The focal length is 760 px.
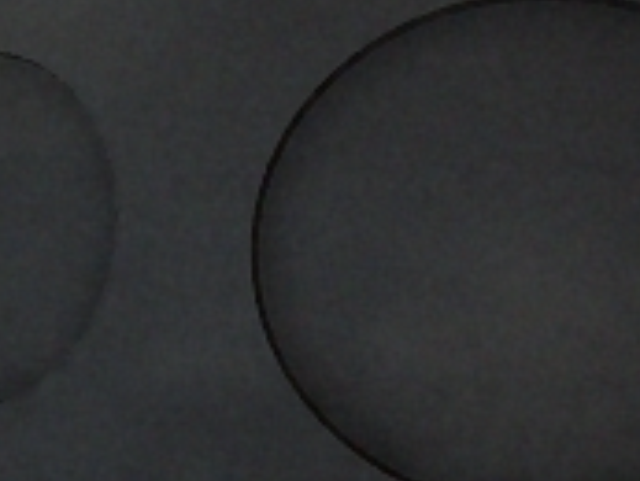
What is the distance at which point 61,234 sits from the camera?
149 mm

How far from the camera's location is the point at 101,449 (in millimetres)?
139

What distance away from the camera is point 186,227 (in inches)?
5.52

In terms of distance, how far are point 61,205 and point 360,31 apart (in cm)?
6.7

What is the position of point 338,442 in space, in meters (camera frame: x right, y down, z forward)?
(0.002, 0.034, 0.131)

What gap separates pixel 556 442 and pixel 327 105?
65mm

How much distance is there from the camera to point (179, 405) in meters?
0.14

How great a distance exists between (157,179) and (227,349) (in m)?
0.04

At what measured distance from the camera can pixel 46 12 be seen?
151mm

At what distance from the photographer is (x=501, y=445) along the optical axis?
0.424ft

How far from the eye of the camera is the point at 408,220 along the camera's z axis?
0.444 ft

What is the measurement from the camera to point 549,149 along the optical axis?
132mm

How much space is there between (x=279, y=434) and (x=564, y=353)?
0.05 metres

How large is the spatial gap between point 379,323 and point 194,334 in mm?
32

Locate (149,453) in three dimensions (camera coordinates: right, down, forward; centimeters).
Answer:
(-3.2, 4.0, 13.7)

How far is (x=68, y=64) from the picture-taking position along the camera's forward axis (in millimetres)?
149

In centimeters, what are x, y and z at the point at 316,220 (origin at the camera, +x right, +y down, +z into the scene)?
(-0.2, -0.4, 13.8)
